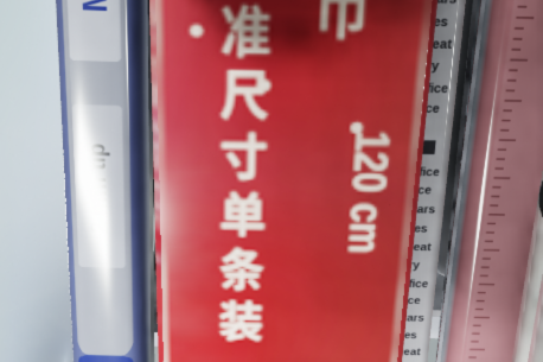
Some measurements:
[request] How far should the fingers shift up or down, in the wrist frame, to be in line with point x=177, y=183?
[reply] 37 millimetres down
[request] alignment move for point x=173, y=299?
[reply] 20 millimetres left / 67 millimetres down
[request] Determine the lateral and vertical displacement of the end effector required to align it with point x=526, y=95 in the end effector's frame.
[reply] 65 millimetres right / 24 millimetres down
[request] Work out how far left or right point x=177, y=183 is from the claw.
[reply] 18 millimetres left
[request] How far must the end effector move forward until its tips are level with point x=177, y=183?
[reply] 51 millimetres
